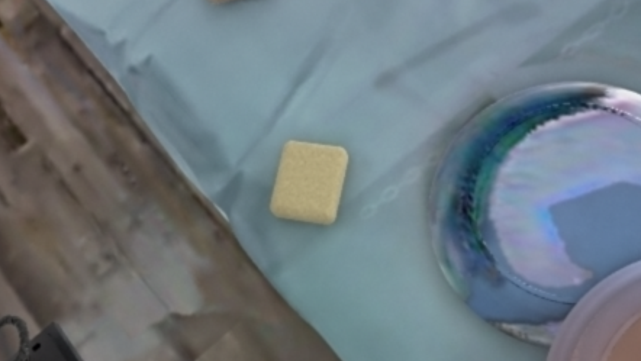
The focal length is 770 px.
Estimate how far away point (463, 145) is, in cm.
71.6
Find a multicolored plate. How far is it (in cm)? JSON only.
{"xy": [556, 232], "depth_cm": 66.6}
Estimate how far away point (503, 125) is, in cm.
70.2
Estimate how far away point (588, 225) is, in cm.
66.2
